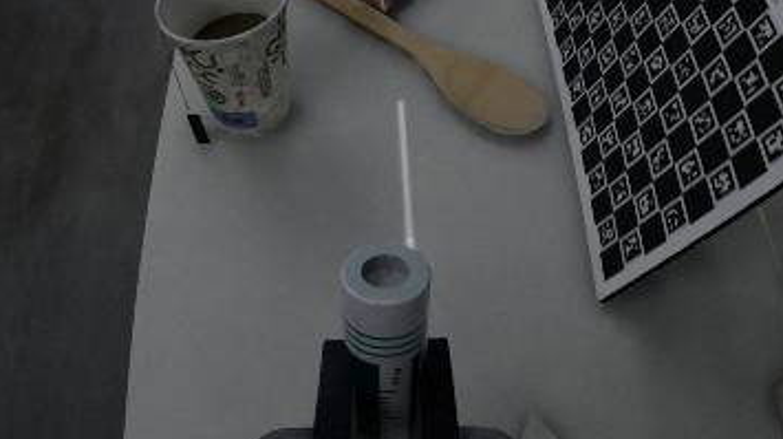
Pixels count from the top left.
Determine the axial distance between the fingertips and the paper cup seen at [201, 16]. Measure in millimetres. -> 342 mm along the approach axis.
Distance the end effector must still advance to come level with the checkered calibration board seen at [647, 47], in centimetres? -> 28.6 cm from the fingertips.
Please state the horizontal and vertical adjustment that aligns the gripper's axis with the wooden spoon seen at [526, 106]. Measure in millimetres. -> The sideways and vertical offset from the gripper's axis to the wooden spoon seen at [526, 106] is 107 mm to the right and 45 mm down.
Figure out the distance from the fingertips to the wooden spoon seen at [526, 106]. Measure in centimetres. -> About 36.6 cm from the wooden spoon seen at [526, 106].
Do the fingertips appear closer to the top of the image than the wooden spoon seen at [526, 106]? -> No.
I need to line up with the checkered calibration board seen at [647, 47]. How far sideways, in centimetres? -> It's 17.2 cm to the right.
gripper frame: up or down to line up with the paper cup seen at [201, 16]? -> To aim directly at the paper cup seen at [201, 16], the end effector must shift, in its own frame, up.
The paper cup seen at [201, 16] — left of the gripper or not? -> Yes
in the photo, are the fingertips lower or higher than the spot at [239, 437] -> In the photo, the fingertips appear higher than the spot at [239, 437].
